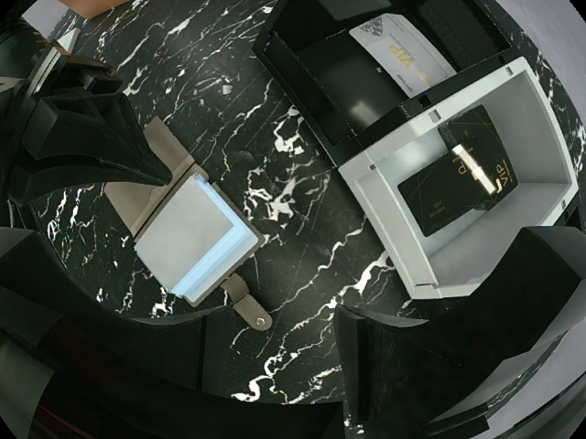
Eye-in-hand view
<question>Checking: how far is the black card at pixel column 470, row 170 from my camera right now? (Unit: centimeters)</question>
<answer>16.5</answer>
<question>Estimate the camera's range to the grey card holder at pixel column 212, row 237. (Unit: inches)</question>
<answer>7.4</answer>
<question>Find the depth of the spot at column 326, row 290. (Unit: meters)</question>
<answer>0.207</answer>
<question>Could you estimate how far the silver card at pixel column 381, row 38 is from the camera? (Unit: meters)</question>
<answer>0.169</answer>
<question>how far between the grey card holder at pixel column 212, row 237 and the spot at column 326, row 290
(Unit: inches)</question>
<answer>4.2</answer>
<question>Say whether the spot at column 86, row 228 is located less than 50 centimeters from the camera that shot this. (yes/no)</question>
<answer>yes</answer>
